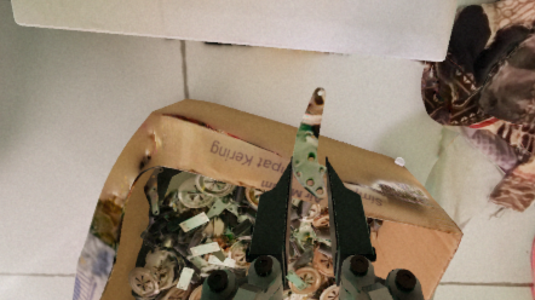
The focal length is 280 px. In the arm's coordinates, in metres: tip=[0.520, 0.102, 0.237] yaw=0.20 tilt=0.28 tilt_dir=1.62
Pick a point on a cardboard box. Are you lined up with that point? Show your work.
Cardboard box: pixel (252, 145)
Where the gripper would land: (301, 102)
Gap right in the image ≈ -0.038 m
Gap up in the image ≈ -0.013 m
Image right, in the arm's axes = (cos(yaw), sin(yaw)) = (cos(0.20), sin(0.20)) = (0.980, 0.199)
Image up, in the arm's axes = (-sin(yaw), cos(yaw)) = (-0.199, 0.980)
Move = gap right * image right + gap up * image up = -0.038 * (0.980, 0.199) + (-0.013) * (-0.199, 0.980) = (-0.035, -0.020) m
Goal = tip + move = (0.520, 0.102) + (-0.035, -0.020) = (0.485, 0.082) m
Distance to move = sqrt((-0.035)^2 + (-0.020)^2) = 0.040 m
Lined up (within 0.02 m)? 0.040 >= 0.02, so no
